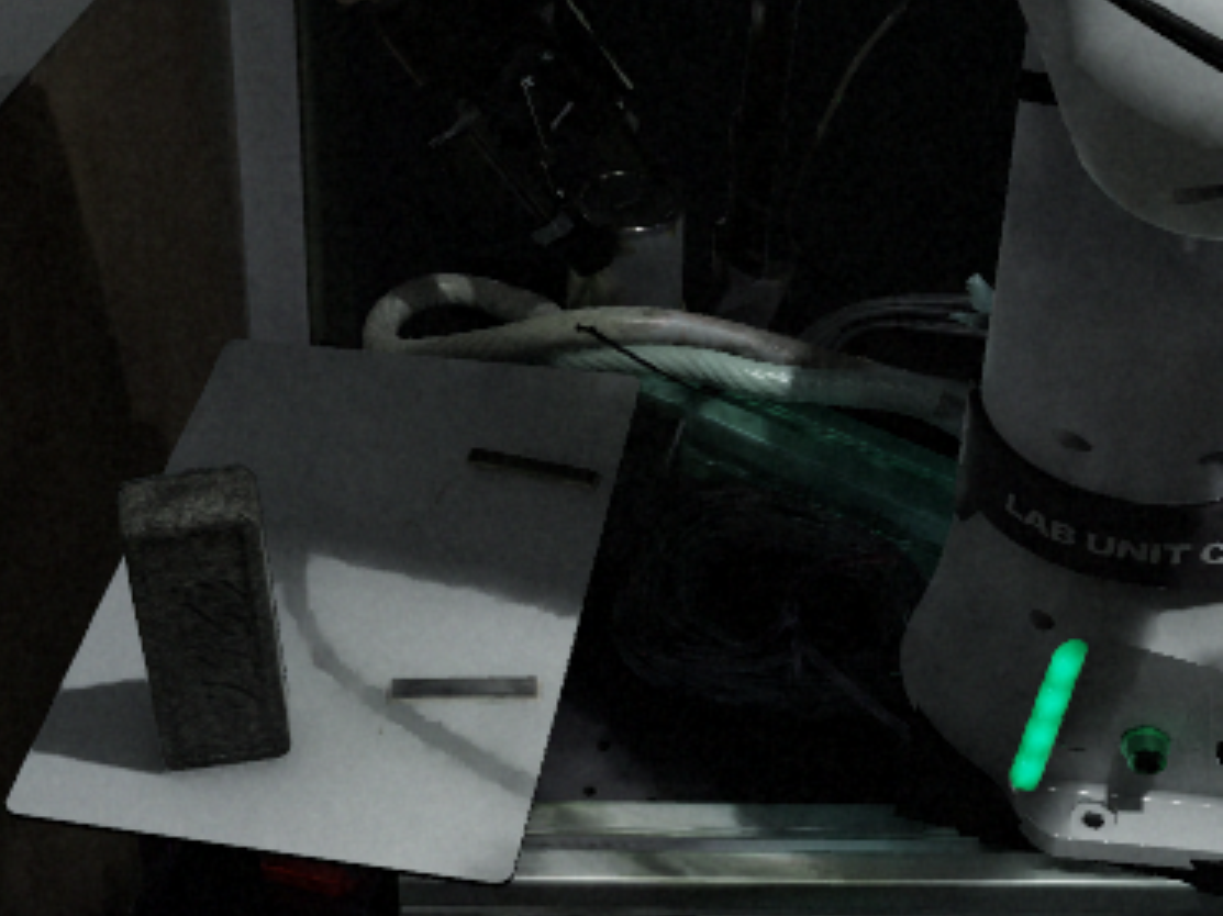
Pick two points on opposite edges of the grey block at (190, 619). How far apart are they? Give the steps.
Actual span ≈ 5.1 cm
Edges: (139, 627), (276, 607)
Span in pixels = sqrt((276 - 139)^2 + (627 - 607)^2) = 138 px
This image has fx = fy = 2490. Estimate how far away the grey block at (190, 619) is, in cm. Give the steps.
Depth = focal length * actual span / span in pixels = 2490 * 5.1 / 138 = 92.0 cm
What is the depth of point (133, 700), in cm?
100.0
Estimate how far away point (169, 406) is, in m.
1.898
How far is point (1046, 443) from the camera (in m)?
0.865
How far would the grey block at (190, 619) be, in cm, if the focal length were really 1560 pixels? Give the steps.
Depth = focal length * actual span / span in pixels = 1560 * 5.1 / 138 = 57.7 cm
